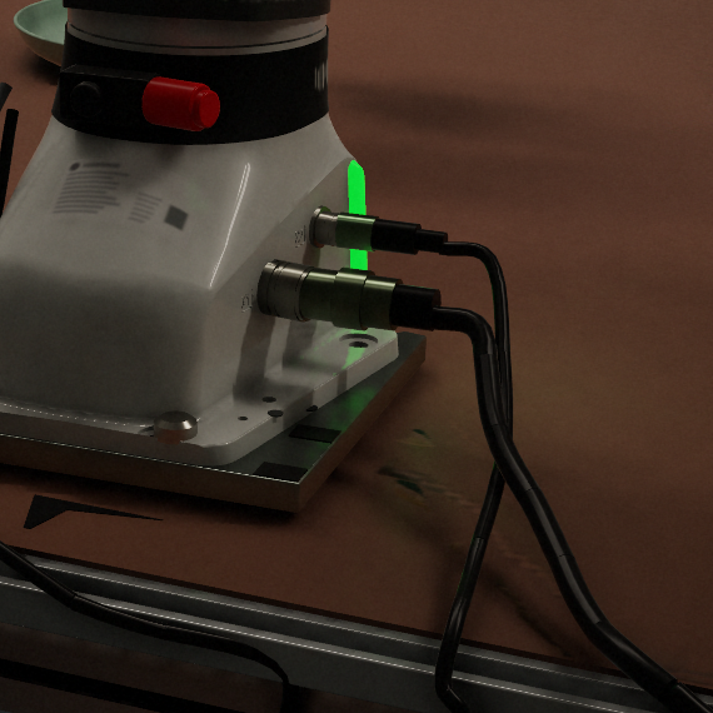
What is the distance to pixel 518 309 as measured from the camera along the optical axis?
1.012m

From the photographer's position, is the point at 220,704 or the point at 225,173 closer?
the point at 220,704

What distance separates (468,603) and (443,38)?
2.982 ft

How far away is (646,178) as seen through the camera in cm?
123.2

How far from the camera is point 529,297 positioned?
3.379 ft

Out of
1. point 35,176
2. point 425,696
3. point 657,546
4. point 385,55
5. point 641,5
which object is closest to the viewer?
point 425,696

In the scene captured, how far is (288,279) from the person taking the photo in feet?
2.708

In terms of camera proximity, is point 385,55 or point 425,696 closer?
point 425,696

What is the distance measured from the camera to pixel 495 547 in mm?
772

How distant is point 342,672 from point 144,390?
0.149 metres

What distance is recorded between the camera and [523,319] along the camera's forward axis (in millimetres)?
1000

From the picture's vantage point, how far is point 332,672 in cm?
71.6

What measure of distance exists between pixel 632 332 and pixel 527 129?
0.361 meters

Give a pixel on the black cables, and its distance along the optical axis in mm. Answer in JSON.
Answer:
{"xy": [485, 515], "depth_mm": 749}

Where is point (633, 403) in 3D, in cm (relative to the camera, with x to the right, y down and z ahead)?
(12.2, 2.1, 90.7)

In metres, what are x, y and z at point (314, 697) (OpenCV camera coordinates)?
(-0.015, 0.121, 0.733)

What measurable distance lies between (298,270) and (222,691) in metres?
0.177

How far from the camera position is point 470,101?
138.3 cm
